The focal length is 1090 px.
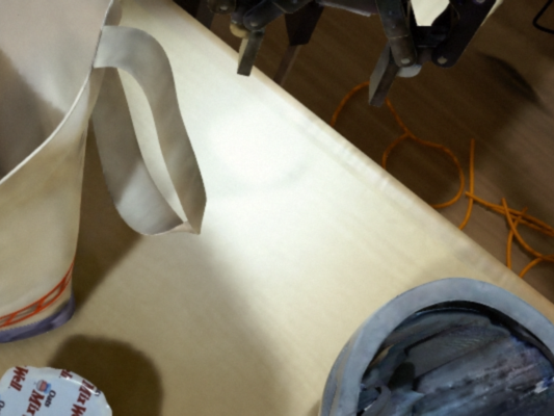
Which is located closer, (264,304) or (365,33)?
(264,304)

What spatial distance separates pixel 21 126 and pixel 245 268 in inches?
8.90

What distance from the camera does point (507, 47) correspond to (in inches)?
78.35

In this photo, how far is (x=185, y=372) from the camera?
0.886 metres

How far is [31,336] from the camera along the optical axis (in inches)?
33.99

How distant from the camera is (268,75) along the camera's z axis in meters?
1.867

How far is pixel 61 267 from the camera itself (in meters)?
0.748

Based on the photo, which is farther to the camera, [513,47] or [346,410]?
[513,47]

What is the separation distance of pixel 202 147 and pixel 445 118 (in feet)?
3.377

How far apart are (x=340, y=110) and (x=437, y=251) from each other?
92.8cm

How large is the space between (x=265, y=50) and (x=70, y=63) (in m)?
1.172

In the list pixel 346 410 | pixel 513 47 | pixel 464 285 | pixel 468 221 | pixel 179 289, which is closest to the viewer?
pixel 346 410

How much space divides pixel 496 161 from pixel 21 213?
53.77 inches

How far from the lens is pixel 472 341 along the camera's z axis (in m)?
0.832

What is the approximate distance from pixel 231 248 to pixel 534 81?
1.194 m

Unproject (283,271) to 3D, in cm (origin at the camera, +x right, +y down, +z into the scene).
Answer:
(0.5, 5.5, 93.2)

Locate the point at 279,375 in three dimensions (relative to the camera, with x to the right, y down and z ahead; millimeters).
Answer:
(2, 139, 901)

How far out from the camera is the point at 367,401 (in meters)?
0.778

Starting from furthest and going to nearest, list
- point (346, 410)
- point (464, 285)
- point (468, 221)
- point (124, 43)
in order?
point (468, 221) → point (464, 285) → point (346, 410) → point (124, 43)

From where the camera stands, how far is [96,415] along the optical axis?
77.8 centimetres

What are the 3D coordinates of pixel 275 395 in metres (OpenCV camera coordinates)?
(-0.001, 0.154, 0.895)

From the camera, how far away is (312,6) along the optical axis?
0.991m

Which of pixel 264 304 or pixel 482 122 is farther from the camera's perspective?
pixel 482 122
